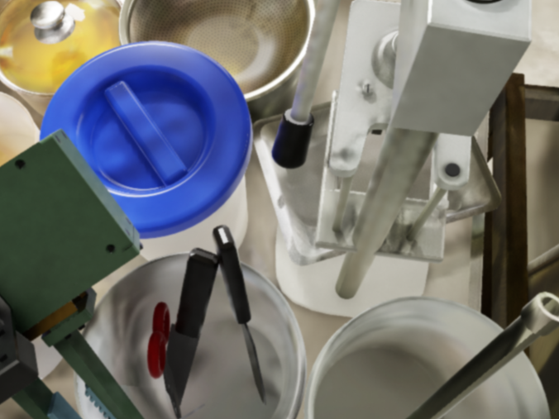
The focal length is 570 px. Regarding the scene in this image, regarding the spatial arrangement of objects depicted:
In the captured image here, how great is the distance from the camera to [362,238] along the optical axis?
1.465ft

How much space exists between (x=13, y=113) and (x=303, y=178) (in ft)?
1.12

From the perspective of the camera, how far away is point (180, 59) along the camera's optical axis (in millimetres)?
502

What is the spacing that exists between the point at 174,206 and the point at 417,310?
21.2cm

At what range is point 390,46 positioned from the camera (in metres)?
0.36

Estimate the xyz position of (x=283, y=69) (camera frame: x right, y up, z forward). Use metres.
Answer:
(0.004, 0.166, 0.681)

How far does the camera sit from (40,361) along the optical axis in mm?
600

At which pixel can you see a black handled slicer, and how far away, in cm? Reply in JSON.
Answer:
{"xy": [183, 349], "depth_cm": 54.3}

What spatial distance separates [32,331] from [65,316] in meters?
0.02

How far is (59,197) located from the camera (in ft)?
0.87

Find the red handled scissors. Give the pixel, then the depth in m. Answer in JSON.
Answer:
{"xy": [153, 353], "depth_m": 0.482}

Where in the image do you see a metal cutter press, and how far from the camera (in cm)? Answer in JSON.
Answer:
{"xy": [452, 29], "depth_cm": 18.5}

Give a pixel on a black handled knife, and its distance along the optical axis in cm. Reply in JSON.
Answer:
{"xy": [225, 255], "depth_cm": 40.1}

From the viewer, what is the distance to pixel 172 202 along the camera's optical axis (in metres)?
0.46

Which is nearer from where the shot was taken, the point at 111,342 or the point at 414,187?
the point at 111,342

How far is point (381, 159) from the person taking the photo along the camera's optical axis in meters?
0.32

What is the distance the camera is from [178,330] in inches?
20.04

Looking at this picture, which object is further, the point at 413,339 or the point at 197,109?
the point at 413,339

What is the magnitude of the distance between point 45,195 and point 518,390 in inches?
14.54

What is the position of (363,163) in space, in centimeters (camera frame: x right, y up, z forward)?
(10.5, 5.8, 72.1)

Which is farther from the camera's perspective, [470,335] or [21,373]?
[470,335]
